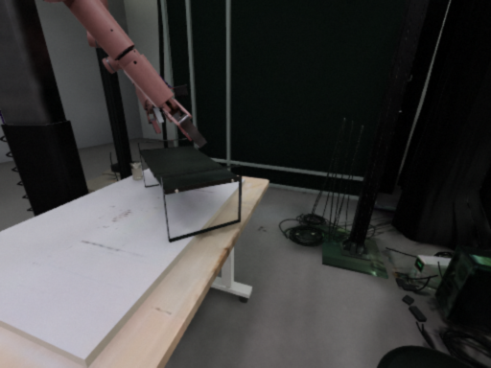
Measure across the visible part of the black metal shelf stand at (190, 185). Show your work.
True span ≈ 21.0 cm
Opposite edges: (162, 190), (241, 177)
Apparent span = sqrt((241 - 162)^2 + (190 - 177)^2) = 80 px
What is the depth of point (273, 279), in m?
1.334
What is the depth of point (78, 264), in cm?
50.1
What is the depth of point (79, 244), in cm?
56.6
